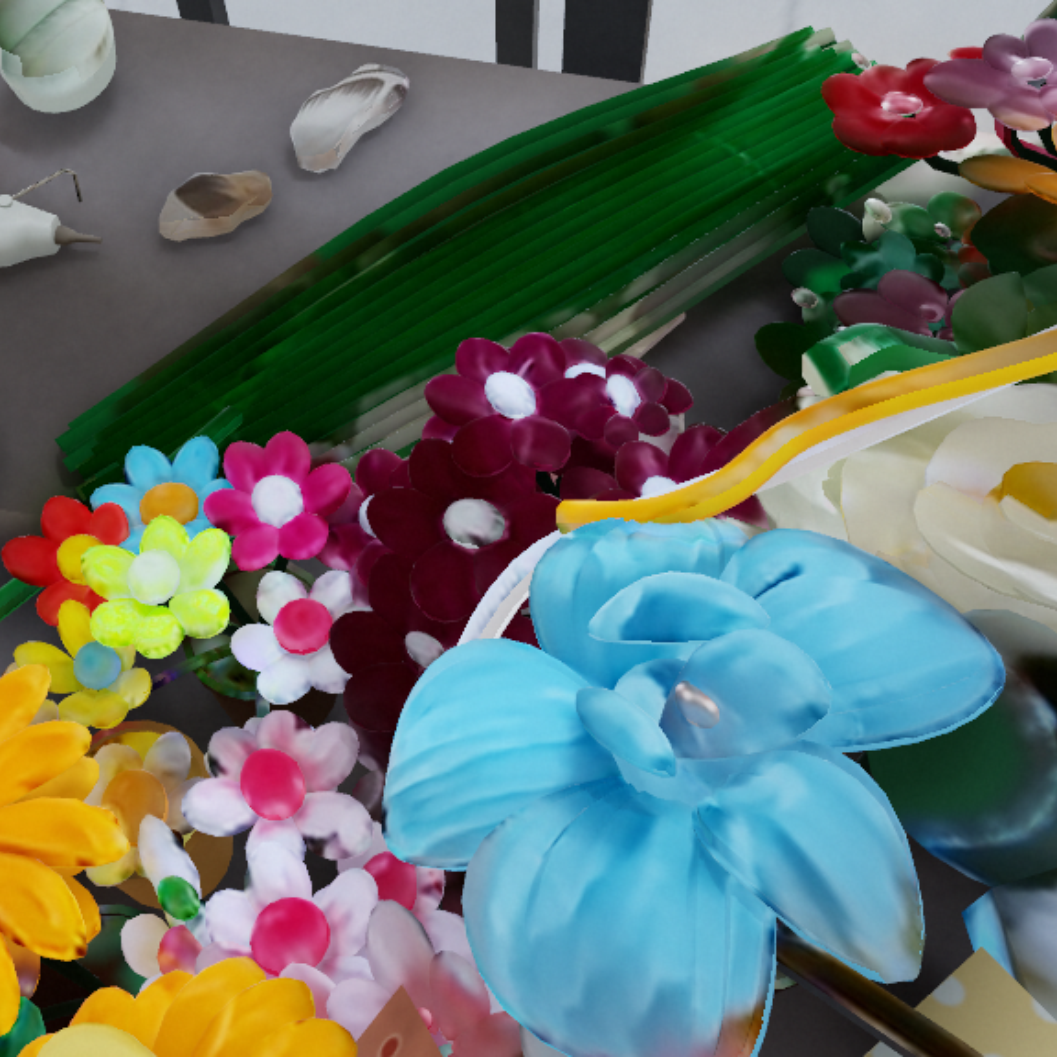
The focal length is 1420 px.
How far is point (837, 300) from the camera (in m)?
0.422
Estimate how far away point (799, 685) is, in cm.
24.0
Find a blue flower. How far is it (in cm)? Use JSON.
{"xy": [619, 870], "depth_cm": 23.2}
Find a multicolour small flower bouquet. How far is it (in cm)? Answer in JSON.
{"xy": [158, 531], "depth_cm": 37.2}
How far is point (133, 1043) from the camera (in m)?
0.248
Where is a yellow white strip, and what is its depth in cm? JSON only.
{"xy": [837, 432], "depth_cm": 28.6}
